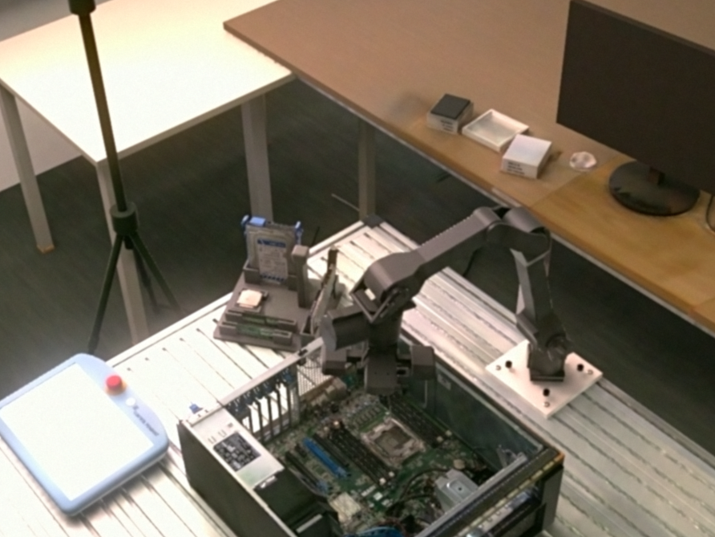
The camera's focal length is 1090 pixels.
Input: How far does the white tray @ (x=491, y=131) sit from the small box @ (x=448, y=116)?
Output: about 0.4 ft
Input: Depth-wise, the tripod @ (x=127, y=232) or the screen @ (x=665, y=76): which comes first?
Output: the screen
Input: Need depth of the small box @ (x=448, y=116) from the camera.
Output: about 9.0 ft
Input: How far into the scene is the white tray @ (x=491, y=131), counting from the camera?
Output: about 9.1 ft
Input: Seen from the camera, which is farther off, the hard drive @ (x=268, y=243) or pixel (x=535, y=95)?
Output: pixel (x=535, y=95)
